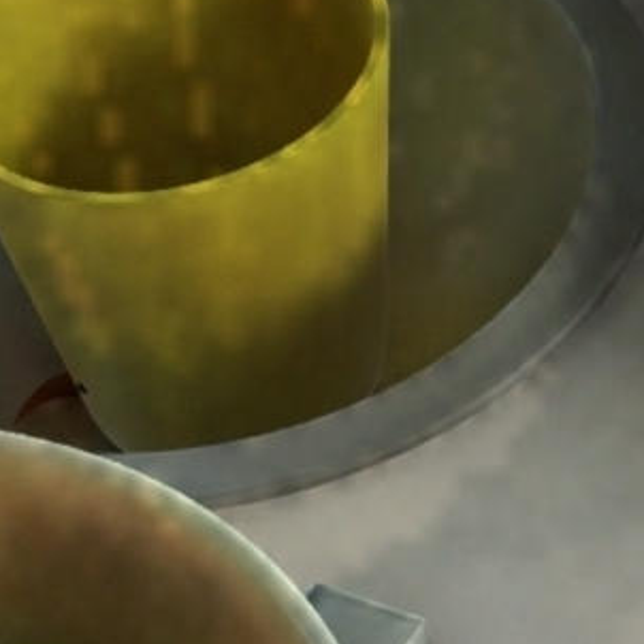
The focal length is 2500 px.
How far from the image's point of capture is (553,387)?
1.255 feet

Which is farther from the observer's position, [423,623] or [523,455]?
[523,455]

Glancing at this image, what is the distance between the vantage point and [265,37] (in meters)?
0.46

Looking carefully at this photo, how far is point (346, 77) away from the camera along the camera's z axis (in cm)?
44.5

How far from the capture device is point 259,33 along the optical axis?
455 mm

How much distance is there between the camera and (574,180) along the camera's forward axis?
1.463 ft

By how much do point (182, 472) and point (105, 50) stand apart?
10.8 centimetres

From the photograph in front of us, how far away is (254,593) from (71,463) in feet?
0.09

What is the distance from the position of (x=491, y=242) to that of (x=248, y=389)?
65 millimetres

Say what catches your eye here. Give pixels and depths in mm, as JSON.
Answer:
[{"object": "yellow cup", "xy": [186, 111], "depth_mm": 468}]

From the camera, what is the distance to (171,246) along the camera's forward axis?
400 mm

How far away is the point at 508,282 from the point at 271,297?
0.206 ft

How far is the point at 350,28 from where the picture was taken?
436 millimetres

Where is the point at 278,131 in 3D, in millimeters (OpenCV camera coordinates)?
(-8, -36, 468)

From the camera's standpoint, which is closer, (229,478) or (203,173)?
(229,478)

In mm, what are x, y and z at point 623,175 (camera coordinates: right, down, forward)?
(50, -24, 411)

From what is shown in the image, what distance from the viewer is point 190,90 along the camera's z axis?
466 mm

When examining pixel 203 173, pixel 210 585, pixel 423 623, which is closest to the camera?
pixel 210 585
